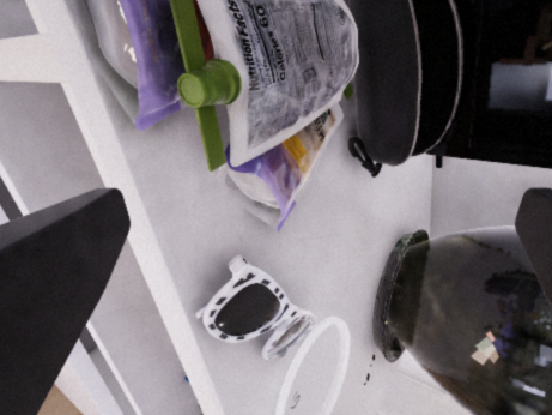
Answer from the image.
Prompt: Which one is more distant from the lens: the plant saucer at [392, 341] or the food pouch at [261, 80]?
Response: plant saucer

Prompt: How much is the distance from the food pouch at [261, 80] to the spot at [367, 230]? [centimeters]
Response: 25.9

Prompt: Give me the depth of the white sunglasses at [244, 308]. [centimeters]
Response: 20.4

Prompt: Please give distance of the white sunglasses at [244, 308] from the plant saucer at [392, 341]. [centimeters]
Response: 39.1

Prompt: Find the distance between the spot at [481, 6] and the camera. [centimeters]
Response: 24.8

